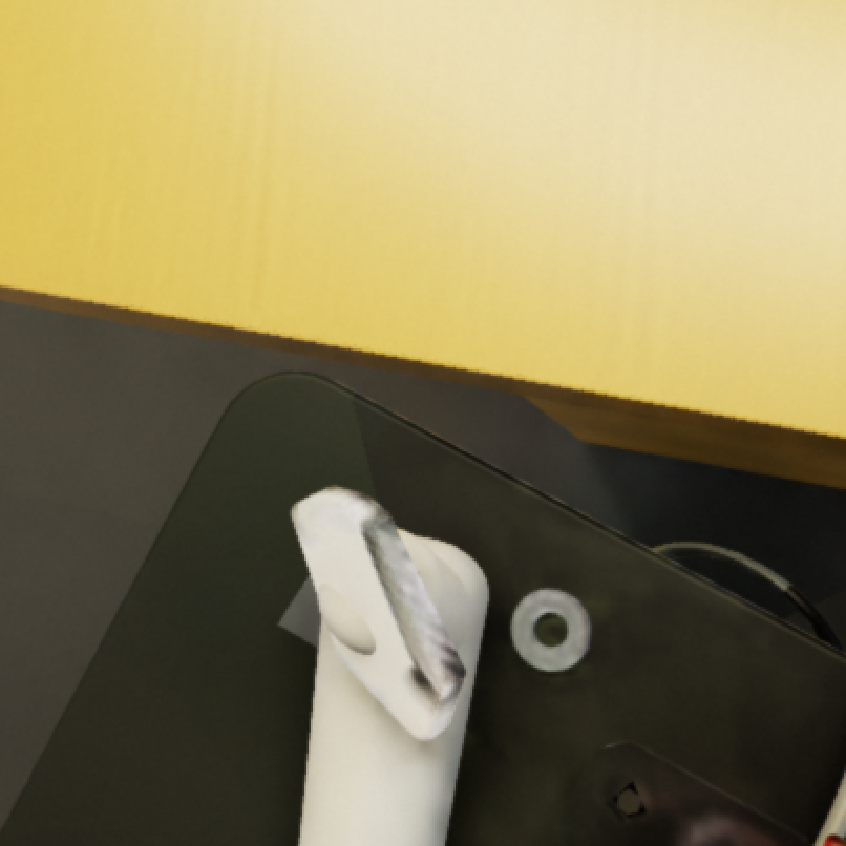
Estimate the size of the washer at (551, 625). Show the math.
Real size: about 2.0 cm
Edges: (551, 587), (551, 671)
Size in pixels = 671 - 587 = 84 px
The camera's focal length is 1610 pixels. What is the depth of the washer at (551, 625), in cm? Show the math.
Depth = focal length * real size / size in pixels = 1610 * 2.0 / 84 = 38.3 cm
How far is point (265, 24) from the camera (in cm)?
43.3
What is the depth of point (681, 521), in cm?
136.3
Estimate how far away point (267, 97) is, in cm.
43.0
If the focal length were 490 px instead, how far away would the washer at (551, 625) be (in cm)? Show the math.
Depth = focal length * real size / size in pixels = 490 * 2.0 / 84 = 11.7 cm
